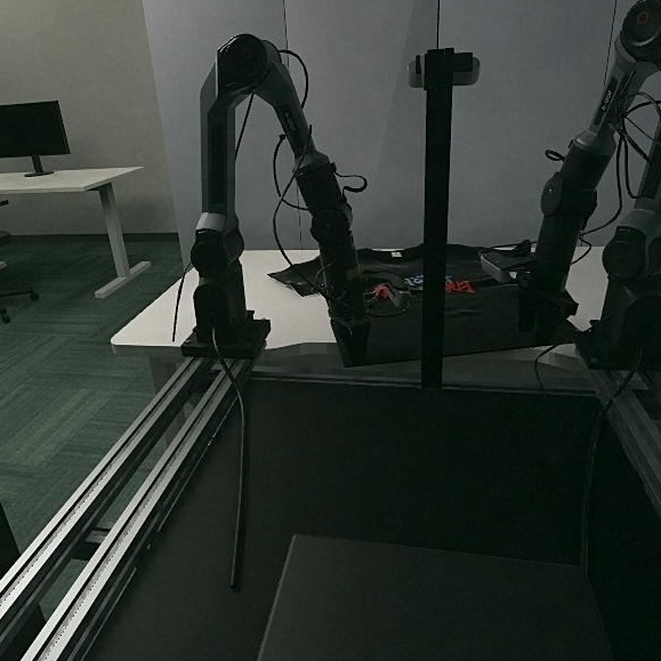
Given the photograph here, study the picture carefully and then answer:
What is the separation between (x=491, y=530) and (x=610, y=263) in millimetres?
417

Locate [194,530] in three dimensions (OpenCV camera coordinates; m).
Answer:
(-0.145, 0.211, 0.561)

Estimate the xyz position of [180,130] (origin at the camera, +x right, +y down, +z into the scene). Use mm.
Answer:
(-442, -590, 1514)

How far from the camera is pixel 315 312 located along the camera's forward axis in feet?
3.62

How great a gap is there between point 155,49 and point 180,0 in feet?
0.48

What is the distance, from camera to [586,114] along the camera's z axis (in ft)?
4.42

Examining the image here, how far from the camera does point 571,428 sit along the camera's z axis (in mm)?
694

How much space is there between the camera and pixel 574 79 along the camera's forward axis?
1.32 meters

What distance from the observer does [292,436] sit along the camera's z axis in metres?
0.70

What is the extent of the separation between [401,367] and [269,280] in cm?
45.9

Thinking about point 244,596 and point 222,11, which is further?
point 222,11

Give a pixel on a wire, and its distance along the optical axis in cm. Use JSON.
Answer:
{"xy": [593, 446], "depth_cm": 65.0}

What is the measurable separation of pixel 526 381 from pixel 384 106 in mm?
930

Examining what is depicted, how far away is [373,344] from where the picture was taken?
3.133 feet

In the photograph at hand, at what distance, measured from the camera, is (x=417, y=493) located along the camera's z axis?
0.60 m

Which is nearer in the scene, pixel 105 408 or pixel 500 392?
pixel 500 392

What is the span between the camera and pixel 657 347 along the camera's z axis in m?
0.75

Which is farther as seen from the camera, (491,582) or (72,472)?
(72,472)
